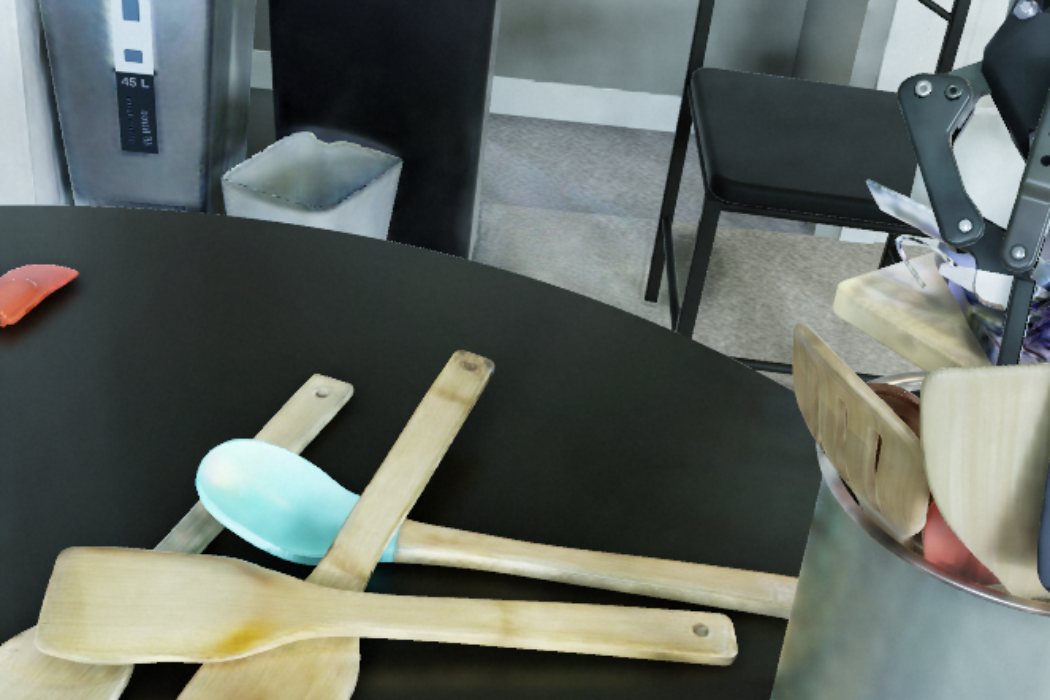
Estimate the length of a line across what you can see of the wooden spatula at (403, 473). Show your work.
Actual size ≈ 2.5 cm
Endpoints: (383, 460), (424, 487)
Size in the image = √((424 - 383)² + (487 - 460)²) = 49 px
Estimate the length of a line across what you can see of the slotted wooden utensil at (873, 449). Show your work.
Actual size ≈ 6.7 cm
Endpoints: (793, 335), (924, 523)
Size in the image = √((924 - 793)² + (523 - 335)²) = 229 px
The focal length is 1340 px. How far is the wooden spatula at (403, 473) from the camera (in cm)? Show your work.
Depth = focal length · actual size / size in the image = 1340 · 2.5 / 49 = 68.4 cm
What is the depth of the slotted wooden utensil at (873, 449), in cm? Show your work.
Depth = focal length · actual size / size in the image = 1340 · 6.7 / 229 = 39.2 cm
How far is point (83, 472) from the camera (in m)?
0.667
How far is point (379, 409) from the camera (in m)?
0.747
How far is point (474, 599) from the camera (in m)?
0.601
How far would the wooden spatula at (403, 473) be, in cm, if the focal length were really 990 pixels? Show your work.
Depth = focal length · actual size / size in the image = 990 · 2.5 / 49 = 50.5 cm
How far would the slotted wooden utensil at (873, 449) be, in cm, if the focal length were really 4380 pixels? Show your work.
Depth = focal length · actual size / size in the image = 4380 · 6.7 / 229 = 128.1 cm
